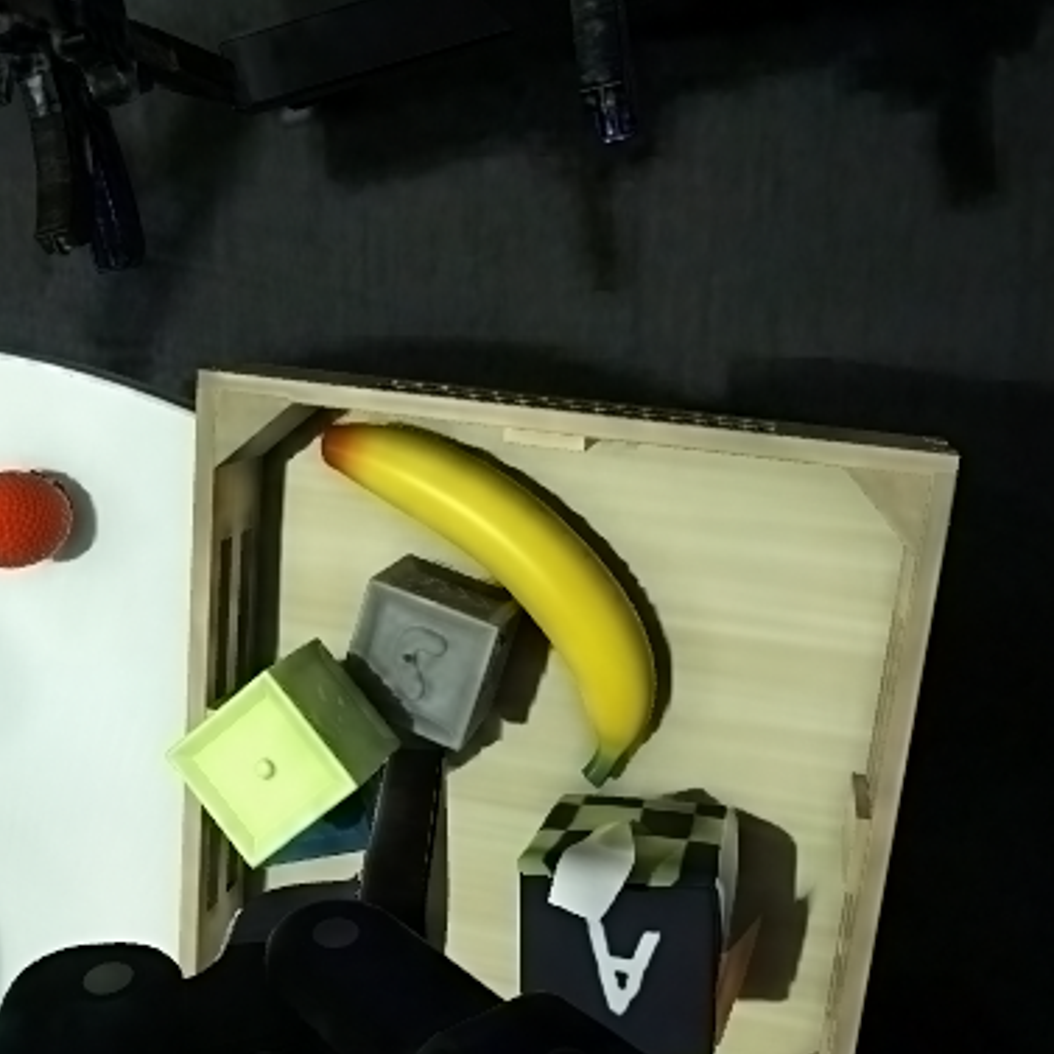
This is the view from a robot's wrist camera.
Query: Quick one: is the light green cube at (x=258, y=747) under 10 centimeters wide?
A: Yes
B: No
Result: A: Yes
